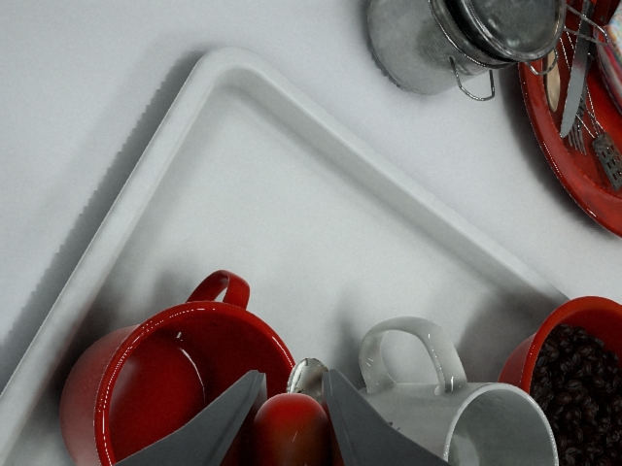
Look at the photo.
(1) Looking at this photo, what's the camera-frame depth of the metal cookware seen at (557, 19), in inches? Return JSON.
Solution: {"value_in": 18.2}
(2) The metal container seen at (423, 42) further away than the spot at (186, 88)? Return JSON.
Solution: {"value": true}
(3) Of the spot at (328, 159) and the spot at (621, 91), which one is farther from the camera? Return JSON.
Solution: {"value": "spot at (621, 91)"}
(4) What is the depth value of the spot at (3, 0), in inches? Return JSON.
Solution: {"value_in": 14.3}
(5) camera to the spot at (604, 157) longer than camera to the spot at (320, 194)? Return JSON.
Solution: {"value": true}
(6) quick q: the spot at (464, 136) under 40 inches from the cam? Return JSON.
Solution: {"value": true}
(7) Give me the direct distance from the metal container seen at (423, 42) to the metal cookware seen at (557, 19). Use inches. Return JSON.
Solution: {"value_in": 3.5}
